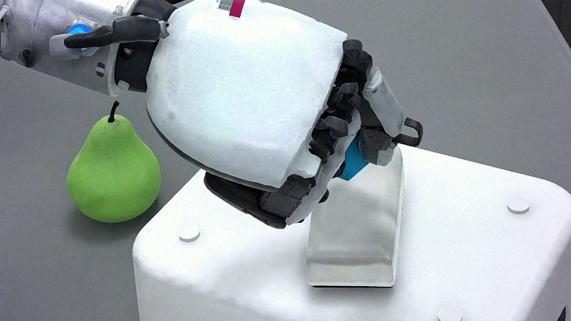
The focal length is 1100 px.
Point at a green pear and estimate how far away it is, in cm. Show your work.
Location: (130, 174)
Opposite edges: (86, 138), (138, 215)
Size in pixels = √((138 − 86)² + (215 − 138)²) = 93 px
Real size ≈ 7.3 cm
Depth = focal length × real size ÷ size in pixels = 1100 × 7.3 ÷ 93 = 86.3 cm
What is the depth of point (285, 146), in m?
0.519
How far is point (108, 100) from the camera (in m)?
1.031
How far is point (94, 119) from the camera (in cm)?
100.9
